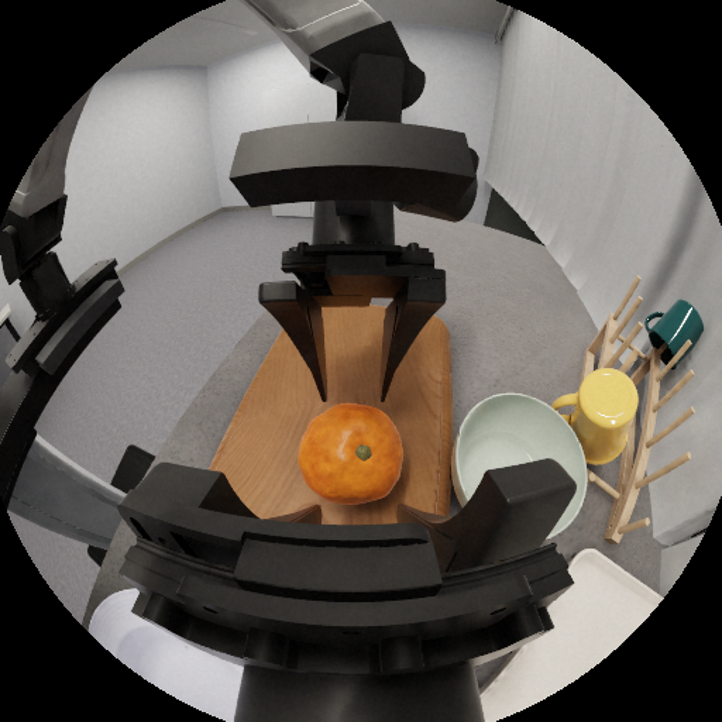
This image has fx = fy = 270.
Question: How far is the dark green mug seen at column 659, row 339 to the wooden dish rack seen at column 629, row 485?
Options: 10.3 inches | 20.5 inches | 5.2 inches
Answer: 10.3 inches

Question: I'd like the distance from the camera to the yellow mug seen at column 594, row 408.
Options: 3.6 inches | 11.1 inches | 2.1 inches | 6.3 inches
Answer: 6.3 inches

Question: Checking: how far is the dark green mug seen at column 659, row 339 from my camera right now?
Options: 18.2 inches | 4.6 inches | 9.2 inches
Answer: 9.2 inches

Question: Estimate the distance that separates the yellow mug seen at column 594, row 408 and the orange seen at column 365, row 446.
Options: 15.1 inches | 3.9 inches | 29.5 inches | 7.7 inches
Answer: 7.7 inches

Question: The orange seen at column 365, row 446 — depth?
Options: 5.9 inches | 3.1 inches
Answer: 5.9 inches

